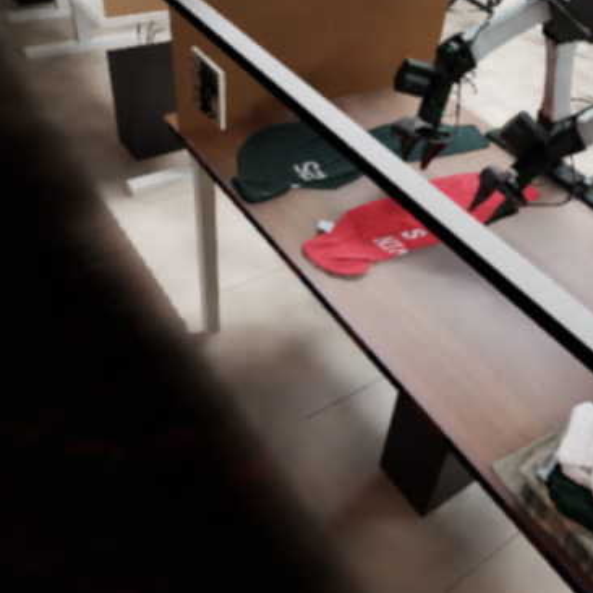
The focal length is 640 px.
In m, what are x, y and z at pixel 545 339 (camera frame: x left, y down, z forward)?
(-0.467, 0.079, 1.160)

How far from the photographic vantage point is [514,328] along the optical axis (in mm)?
1177

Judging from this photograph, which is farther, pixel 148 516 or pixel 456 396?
pixel 148 516

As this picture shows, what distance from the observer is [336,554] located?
5.349 feet

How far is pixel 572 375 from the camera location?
110.2cm

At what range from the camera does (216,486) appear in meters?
1.751

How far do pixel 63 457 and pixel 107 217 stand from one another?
1053 mm

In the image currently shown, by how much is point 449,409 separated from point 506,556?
82.4 cm

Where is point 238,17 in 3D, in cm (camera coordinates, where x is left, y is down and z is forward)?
(13.0, -65.8, 148.3)

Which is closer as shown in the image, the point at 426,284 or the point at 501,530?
the point at 426,284

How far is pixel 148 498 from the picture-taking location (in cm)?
172.3

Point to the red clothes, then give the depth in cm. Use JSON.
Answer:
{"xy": [401, 230], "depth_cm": 135.9}

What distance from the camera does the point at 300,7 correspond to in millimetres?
1544

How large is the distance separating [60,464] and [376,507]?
850 mm

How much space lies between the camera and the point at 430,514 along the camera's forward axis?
5.624 feet

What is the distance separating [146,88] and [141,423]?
1437 mm

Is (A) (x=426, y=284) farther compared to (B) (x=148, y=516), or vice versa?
(B) (x=148, y=516)

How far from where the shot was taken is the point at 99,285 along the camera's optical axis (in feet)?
7.449
